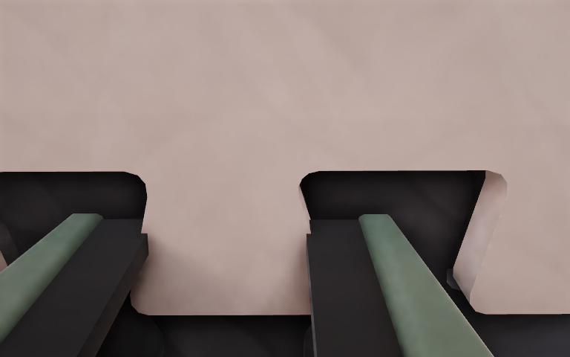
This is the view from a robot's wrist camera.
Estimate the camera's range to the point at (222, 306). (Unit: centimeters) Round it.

8 cm

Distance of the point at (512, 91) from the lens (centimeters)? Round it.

7 cm

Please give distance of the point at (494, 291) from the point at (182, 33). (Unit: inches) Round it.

2 in

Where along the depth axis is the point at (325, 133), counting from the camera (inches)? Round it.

3 in

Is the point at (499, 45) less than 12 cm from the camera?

yep

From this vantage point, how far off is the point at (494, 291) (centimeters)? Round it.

8 cm

